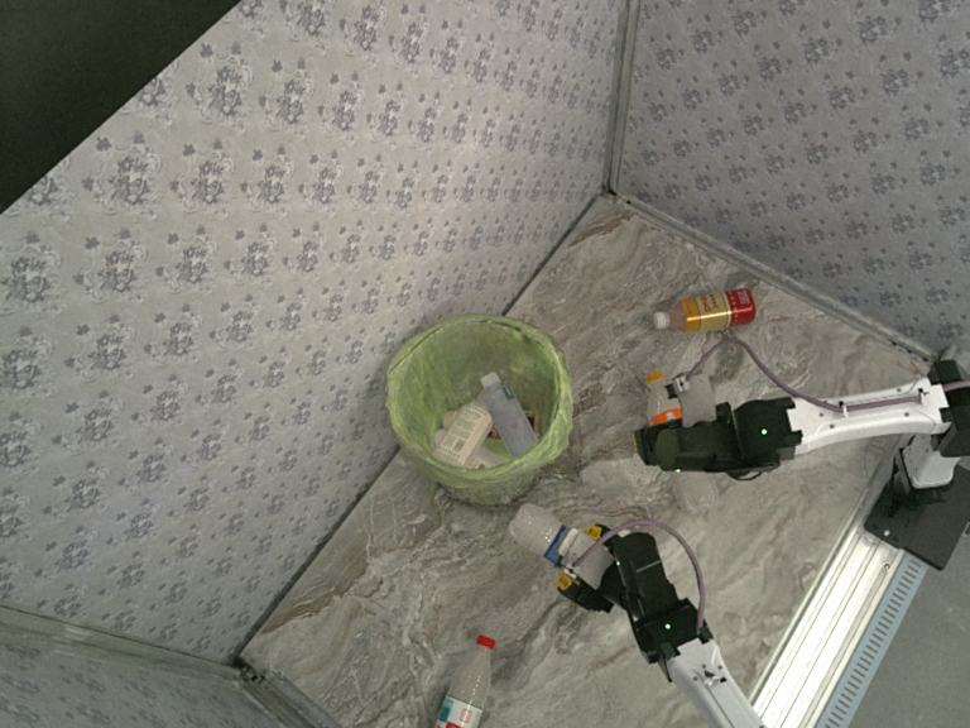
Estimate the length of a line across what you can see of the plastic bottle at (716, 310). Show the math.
Physical size ~ 16.6 cm
Endpoints: (665, 319), (756, 304)
Size in pixels = sqrt((756 - 665)**2 + (319 - 304)**2) = 92 px
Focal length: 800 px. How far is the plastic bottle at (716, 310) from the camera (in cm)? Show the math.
Depth = focal length * physical size / size in pixels = 800 * 16.6 / 92 = 144.3 cm
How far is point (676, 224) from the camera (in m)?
1.692
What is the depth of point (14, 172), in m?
1.806
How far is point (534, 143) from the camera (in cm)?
131.1
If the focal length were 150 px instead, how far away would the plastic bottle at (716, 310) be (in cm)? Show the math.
Depth = focal length * physical size / size in pixels = 150 * 16.6 / 92 = 27.1 cm
